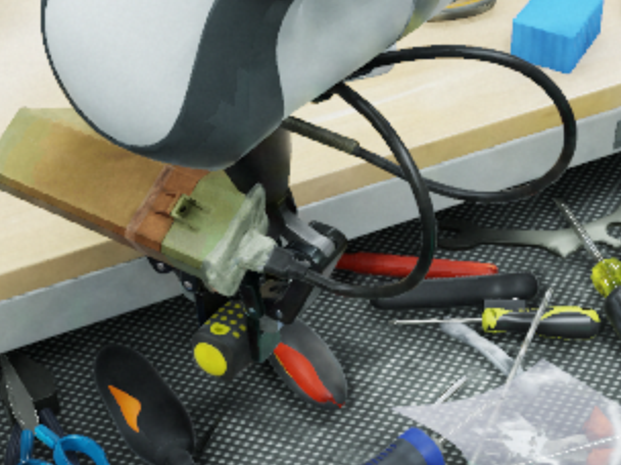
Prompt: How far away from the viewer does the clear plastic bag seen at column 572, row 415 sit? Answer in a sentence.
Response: The clear plastic bag seen at column 572, row 415 sits 74.7 centimetres from the camera.

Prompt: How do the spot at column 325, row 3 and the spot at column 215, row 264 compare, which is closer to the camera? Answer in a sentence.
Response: Of the spot at column 325, row 3 and the spot at column 215, row 264, the camera is closer to the spot at column 325, row 3.

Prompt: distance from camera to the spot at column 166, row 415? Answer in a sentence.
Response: The estimated depth of the spot at column 166, row 415 from the camera is 75.1 centimetres.

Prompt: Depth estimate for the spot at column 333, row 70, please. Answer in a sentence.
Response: The spot at column 333, row 70 lies at roughly 44.5 centimetres from the camera.

